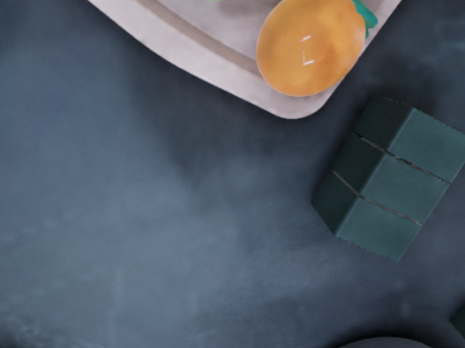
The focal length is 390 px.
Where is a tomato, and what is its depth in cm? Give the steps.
Pixel: (321, 29)
Edge pixels: (282, 0), (350, 69)
Apparent size = sqrt((350 - 282)^2 + (69 - 0)^2) = 97 px
Actual size ≈ 3.9 cm
Depth = focal length * actual size / apparent size = 390 * 3.9 / 97 = 15.7 cm
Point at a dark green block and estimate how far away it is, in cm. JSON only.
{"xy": [361, 171], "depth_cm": 17.7}
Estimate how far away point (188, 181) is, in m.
0.201
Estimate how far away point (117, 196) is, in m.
0.199
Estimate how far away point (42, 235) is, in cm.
20.2
